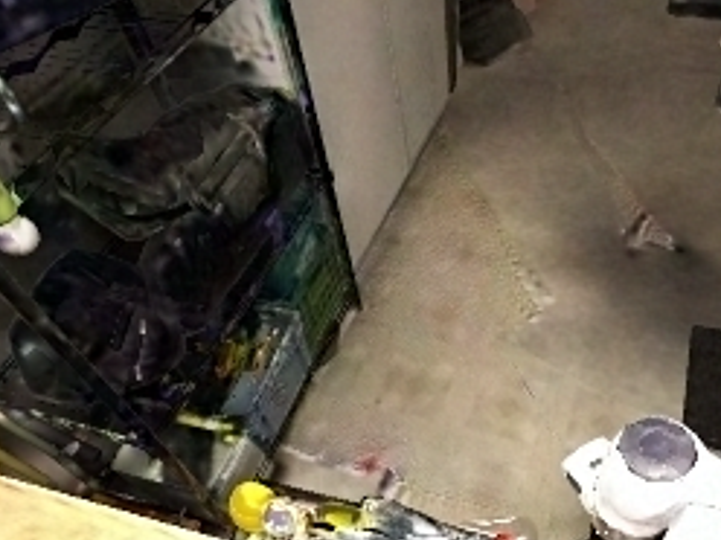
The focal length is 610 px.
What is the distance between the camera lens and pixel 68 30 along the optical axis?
121.9 cm

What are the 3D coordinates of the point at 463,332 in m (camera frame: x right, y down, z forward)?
(0.385, 0.228, 2.032)

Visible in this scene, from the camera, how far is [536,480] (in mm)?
1617

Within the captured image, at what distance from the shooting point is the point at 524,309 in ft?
6.71

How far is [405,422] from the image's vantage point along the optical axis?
1840 mm

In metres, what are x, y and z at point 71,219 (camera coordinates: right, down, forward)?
(-0.687, -0.105, 1.698)

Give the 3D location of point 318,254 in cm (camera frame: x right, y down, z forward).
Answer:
(-8.9, -2.9, 188.6)

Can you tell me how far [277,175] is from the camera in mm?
1507

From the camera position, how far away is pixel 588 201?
2347 millimetres

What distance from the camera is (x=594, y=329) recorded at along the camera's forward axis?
75.89 inches

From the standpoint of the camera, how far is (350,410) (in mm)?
1912

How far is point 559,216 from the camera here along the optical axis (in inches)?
91.45

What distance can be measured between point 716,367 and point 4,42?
188.4 cm

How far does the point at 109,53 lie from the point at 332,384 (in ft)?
3.58
